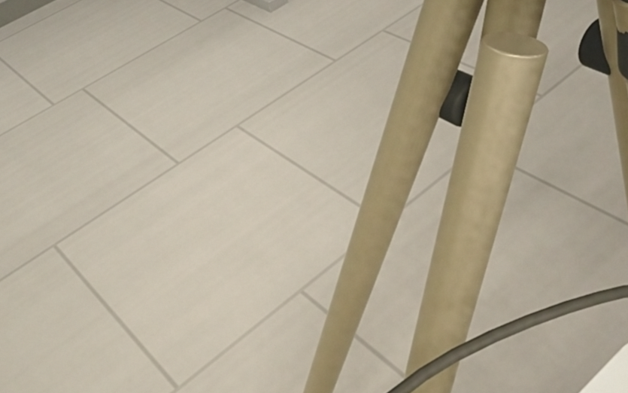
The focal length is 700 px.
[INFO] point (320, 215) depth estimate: 1.43m
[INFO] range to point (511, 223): 1.33m
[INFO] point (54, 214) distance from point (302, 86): 0.66m
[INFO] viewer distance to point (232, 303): 1.30m
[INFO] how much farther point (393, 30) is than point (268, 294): 0.57m
